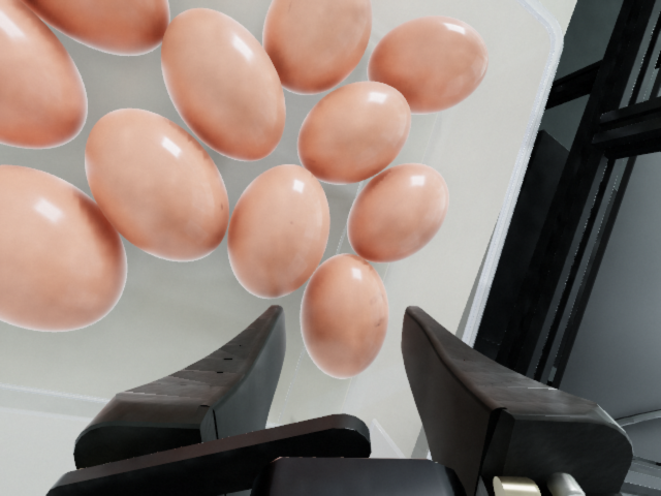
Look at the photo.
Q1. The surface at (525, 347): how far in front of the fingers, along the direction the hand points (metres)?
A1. approximately 0.114 metres

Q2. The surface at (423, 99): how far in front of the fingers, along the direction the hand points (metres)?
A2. approximately 0.052 metres

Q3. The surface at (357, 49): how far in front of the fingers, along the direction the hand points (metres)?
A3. approximately 0.039 metres

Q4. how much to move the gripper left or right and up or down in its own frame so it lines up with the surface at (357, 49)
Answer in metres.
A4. 0.005 metres right; 0.110 metres up

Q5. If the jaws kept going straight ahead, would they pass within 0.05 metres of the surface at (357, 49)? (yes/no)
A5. no

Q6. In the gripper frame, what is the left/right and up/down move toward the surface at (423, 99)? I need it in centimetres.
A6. 3.8 centimetres right; 9.3 centimetres up

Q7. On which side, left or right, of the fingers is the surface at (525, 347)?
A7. right

